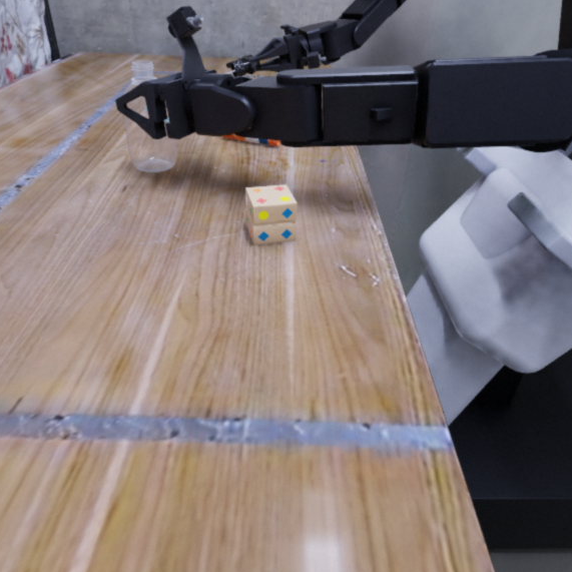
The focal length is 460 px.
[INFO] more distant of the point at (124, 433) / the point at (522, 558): the point at (522, 558)
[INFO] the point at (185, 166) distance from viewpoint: 671 mm
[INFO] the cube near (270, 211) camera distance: 482 mm
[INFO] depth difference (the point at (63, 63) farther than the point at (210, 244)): 682 mm
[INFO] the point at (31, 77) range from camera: 1056 mm
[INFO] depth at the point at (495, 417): 1103 mm
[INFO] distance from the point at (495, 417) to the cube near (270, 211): 894 mm
